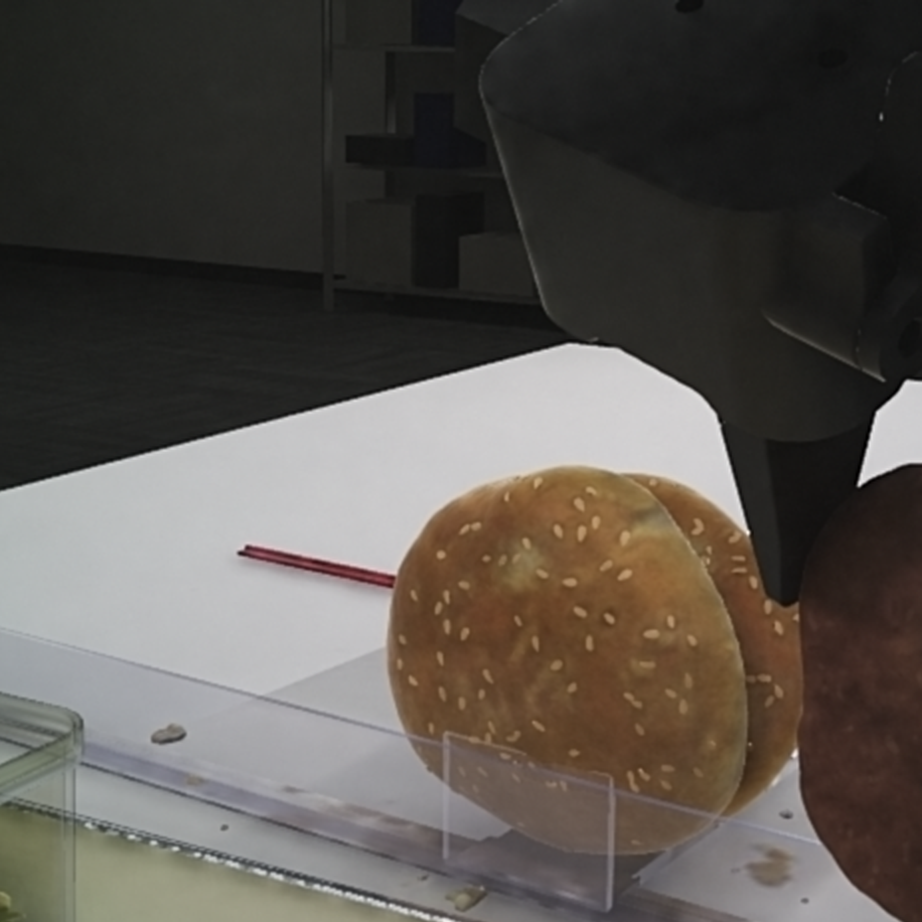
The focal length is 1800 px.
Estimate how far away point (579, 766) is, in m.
0.37
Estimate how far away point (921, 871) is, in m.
0.28
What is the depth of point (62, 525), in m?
0.68
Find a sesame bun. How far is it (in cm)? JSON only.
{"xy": [587, 672], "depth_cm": 36.5}
